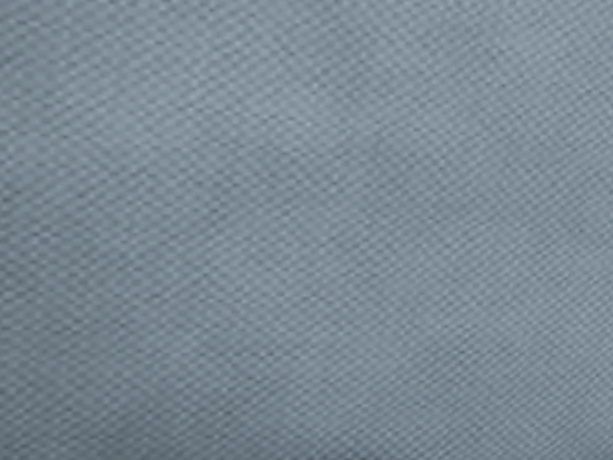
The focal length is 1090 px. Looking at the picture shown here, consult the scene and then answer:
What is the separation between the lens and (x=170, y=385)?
0.15 m

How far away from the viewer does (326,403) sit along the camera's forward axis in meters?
0.16

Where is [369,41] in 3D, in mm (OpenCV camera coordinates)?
(8, -25, 145)

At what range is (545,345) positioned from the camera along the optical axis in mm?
174

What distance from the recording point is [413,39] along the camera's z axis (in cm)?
14.7

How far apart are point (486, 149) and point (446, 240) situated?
1.5cm

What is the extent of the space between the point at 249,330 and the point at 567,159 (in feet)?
0.18

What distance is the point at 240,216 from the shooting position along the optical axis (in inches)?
5.80

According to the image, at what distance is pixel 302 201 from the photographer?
15.0 cm

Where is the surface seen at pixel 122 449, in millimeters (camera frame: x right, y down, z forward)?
(-25, 30, 154)

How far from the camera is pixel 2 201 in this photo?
0.14 metres

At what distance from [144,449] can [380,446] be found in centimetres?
3.7

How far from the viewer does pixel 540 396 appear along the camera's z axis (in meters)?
0.18

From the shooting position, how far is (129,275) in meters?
0.14

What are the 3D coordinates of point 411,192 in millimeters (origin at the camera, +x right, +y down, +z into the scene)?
(15, -5, 155)
